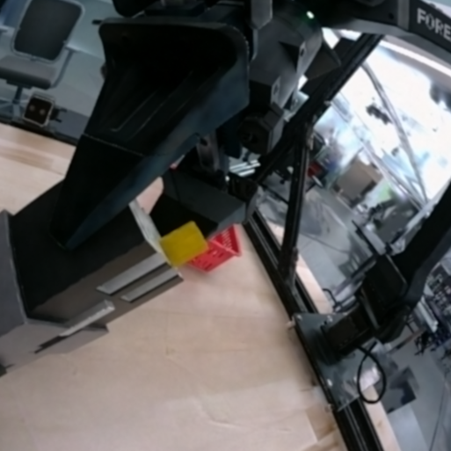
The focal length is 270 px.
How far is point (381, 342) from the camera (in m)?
0.281
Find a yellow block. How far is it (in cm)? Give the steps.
Position in the image: (181, 238)
Edge pixels: (175, 230), (191, 258)
Size in the image = sqrt((191 - 175)**2 + (258 - 230)**2) = 32 px
Actual size ~ 1.3 cm
Distance from the camera = focal length * actual size / size in the image = 270 * 1.3 / 32 = 11.0 cm
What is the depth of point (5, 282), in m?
0.074
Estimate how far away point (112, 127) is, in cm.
7.6
